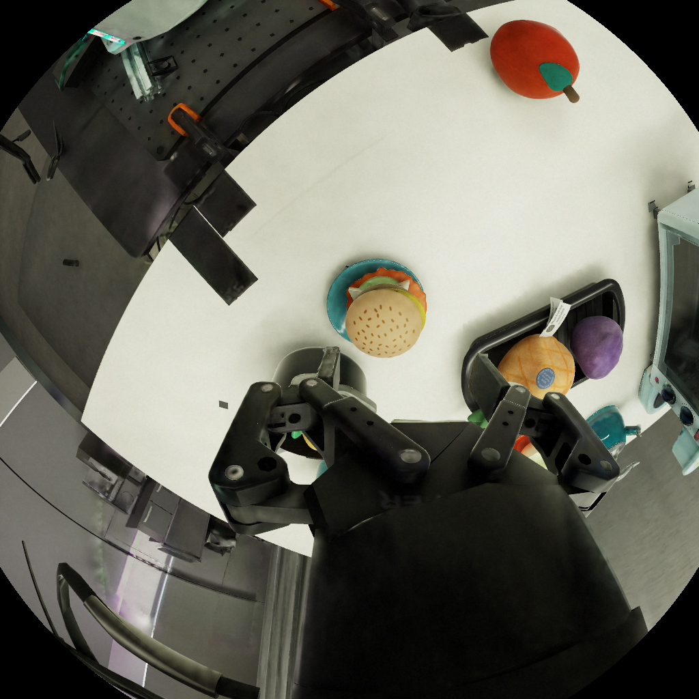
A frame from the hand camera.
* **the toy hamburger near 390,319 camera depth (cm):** 22.4
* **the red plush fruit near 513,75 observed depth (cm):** 12.4
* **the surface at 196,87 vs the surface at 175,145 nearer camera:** surface at 196,87
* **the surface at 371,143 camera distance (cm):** 20.2
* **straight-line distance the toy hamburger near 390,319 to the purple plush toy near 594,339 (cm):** 24.6
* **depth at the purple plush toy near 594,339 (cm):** 23.8
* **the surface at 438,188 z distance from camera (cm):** 22.2
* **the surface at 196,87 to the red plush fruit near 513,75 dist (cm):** 30.8
